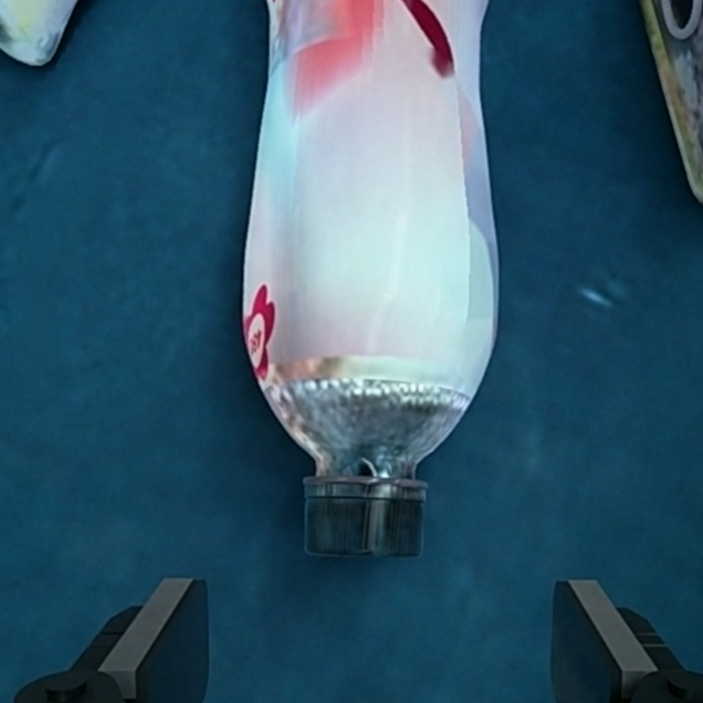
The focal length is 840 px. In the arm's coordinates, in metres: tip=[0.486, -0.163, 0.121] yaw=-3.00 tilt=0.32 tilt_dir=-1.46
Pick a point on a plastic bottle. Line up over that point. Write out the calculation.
Plastic bottle: pixel (412, 197)
Where the gripper would land: (378, 593)
Gap right in the image ≈ 0.007 m
Gap up in the image ≈ 0.096 m
Image right, in the arm's axes = (cos(yaw), sin(yaw)) = (cos(-3.00), sin(-3.00)) = (-0.990, -0.141)
Image up, in the arm's axes = (-sin(yaw), cos(yaw)) = (0.141, -0.990)
Move = gap right × image right + gap up × image up = 0.007 × (-0.990, -0.141) + 0.096 × (0.141, -0.990) = (0.007, -0.096) m
Target = tip + move = (0.486, -0.163) + (0.007, -0.096) = (0.493, -0.259) m
Distance to move = √(0.007² + (-0.096)²) = 0.096 m
Lined up before moving (within 0.02 m)? 0.096 ≥ 0.02, so no
